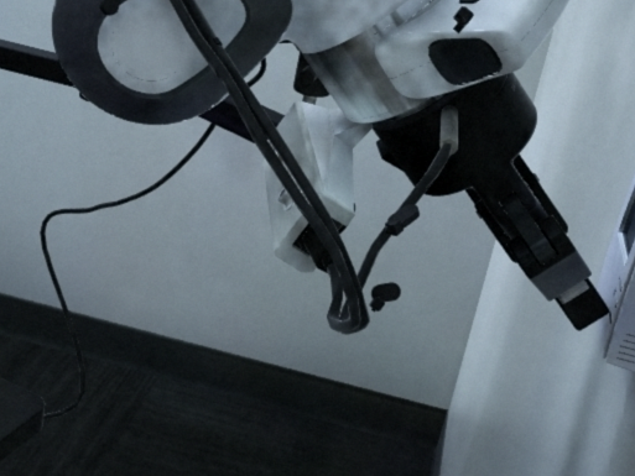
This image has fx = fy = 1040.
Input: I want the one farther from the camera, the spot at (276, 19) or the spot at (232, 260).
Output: spot at (232, 260)
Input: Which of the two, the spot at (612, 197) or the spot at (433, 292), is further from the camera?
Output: spot at (433, 292)
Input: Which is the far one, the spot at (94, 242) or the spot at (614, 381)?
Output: spot at (94, 242)
